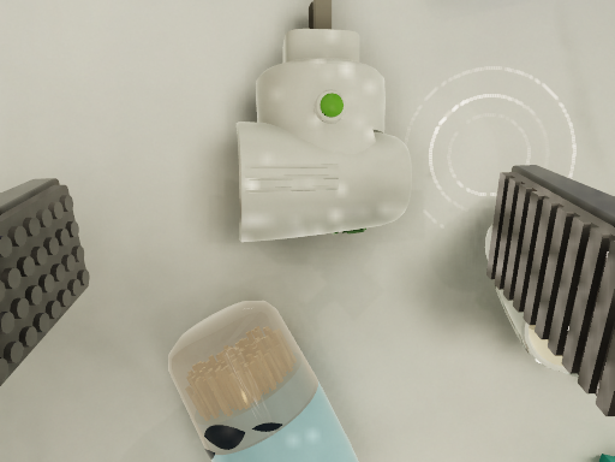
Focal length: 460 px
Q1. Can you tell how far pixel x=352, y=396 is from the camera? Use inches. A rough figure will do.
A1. 7 in

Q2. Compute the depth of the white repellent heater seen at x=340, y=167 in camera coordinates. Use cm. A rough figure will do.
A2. 13 cm

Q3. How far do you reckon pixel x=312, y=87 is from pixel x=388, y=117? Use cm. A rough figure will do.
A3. 5 cm

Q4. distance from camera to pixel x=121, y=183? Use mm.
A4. 177 mm

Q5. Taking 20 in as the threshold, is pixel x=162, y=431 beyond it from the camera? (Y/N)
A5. N

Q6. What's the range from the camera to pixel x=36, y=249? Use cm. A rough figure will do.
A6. 7 cm

